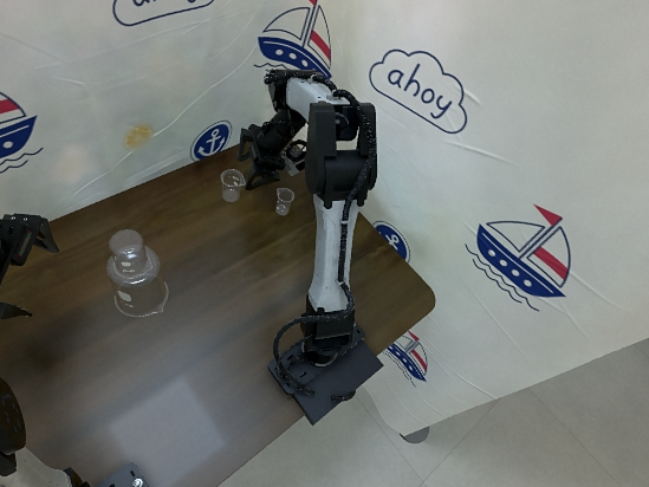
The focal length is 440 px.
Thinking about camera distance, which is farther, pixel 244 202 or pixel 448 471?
pixel 448 471

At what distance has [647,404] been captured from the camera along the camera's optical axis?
6.077ft

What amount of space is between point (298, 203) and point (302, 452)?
881 millimetres

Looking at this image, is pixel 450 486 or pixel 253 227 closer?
pixel 253 227

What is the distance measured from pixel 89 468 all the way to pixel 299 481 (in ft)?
2.889

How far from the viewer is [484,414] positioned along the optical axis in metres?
1.660

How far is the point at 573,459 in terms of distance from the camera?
1.650 metres

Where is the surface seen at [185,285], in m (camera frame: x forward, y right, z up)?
(0.866, -0.283, -0.085)

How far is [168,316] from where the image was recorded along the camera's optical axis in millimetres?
825

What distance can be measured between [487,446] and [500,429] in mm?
89

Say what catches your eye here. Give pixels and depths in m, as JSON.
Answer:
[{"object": "large clear glass beaker", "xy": [147, 298], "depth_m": 0.764}, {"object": "small clear glass beaker", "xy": [229, 187], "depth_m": 0.953}]

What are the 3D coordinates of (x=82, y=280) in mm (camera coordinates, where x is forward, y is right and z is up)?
(821, -470, -72)

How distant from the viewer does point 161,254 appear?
89.0cm

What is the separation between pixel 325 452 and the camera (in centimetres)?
145.4

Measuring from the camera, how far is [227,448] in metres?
0.728

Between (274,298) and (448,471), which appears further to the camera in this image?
(448,471)

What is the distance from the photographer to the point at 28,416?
0.682m

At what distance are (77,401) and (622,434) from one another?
76.87 inches
